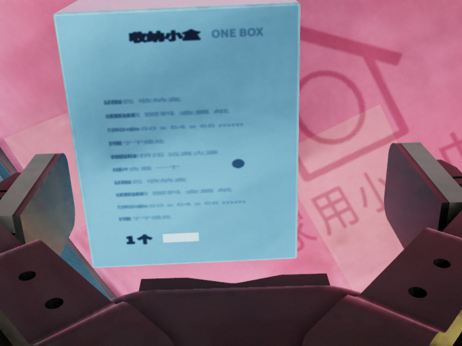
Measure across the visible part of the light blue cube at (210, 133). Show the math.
True span ≈ 7.0 cm
Endpoints: (71, 133), (298, 133)
Apparent span = 298 − 71 = 227 px
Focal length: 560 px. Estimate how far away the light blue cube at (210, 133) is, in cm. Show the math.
Distance from the camera = focal length × true span / apparent span = 560 × 7.0 / 227 = 17.3 cm
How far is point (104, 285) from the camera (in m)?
0.279
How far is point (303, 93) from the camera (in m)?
0.245
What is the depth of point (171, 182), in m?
0.181
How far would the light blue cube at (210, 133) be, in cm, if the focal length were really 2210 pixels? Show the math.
Distance from the camera = focal length × true span / apparent span = 2210 × 7.0 / 227 = 68.1 cm
